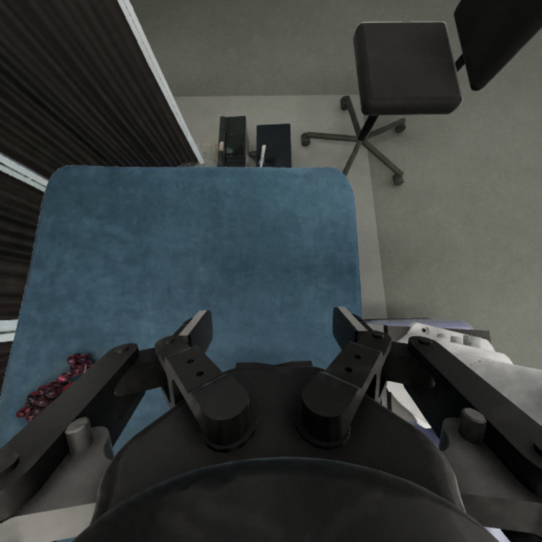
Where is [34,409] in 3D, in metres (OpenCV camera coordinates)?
(-0.421, 0.246, 0.368)

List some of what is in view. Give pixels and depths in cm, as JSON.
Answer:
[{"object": "dark rectangular box", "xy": [268, 152], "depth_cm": 114.9}, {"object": "office chair", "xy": [423, 55], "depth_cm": 85.7}]

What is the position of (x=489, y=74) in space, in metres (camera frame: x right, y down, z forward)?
(0.780, -0.698, 0.736)

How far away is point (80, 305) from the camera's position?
42.7 centimetres

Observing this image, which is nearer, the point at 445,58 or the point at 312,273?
the point at 312,273

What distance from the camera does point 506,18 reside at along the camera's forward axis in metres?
0.67

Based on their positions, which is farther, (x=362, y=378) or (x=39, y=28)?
(x=39, y=28)

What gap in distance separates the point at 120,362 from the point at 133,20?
1069mm

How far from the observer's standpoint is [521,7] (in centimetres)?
63.0

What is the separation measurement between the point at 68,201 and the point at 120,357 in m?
0.58

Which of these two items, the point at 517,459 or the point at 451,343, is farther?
the point at 451,343

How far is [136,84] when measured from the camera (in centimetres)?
78.6

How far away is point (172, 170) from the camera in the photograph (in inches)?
19.02

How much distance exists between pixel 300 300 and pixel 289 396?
0.37 metres

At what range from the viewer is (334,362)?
7.4cm

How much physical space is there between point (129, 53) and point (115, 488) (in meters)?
1.13

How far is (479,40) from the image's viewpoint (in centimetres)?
75.3

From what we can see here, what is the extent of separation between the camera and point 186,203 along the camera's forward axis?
1.538 feet
